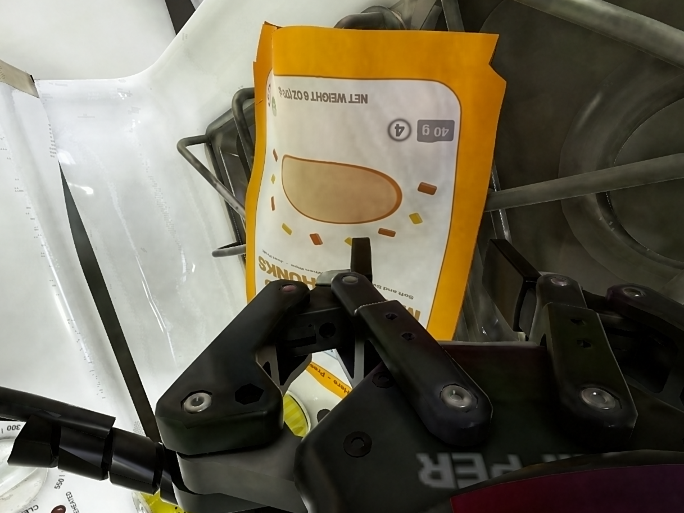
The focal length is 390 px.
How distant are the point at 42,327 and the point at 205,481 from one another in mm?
296

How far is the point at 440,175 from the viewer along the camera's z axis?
0.159 meters

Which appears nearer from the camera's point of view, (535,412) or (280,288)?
(535,412)

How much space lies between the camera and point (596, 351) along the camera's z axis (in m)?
0.083

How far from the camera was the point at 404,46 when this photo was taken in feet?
0.457

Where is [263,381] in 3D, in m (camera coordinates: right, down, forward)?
(-0.016, 0.025, 0.080)

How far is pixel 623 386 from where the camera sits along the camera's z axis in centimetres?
7.3

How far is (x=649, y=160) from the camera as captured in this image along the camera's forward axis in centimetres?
11.8

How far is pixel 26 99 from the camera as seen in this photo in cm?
31.2

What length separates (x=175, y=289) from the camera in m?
0.397

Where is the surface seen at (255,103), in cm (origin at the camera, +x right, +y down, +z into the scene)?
(-4.4, -7.8, 20.2)

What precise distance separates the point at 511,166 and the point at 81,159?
1.175 ft

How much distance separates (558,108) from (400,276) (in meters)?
0.105

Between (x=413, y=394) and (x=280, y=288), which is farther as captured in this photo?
(x=280, y=288)

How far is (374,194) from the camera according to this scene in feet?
0.543

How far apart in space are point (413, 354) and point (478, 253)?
0.499ft

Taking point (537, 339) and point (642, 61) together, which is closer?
point (537, 339)
